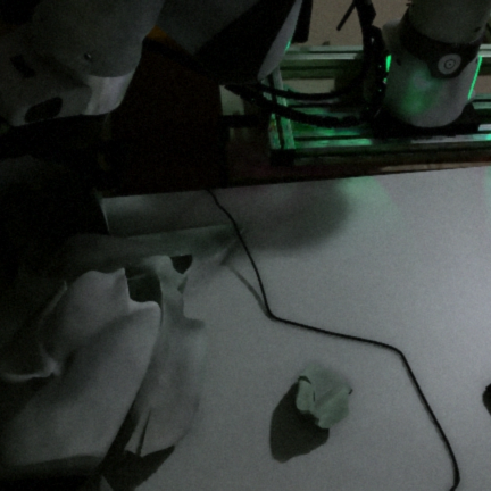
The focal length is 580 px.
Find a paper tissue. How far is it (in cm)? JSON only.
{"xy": [325, 400], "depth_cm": 63.5}
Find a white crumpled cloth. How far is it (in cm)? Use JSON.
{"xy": [72, 391], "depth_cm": 47.7}
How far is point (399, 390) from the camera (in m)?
0.701
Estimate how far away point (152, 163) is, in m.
1.872
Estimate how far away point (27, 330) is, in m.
0.531
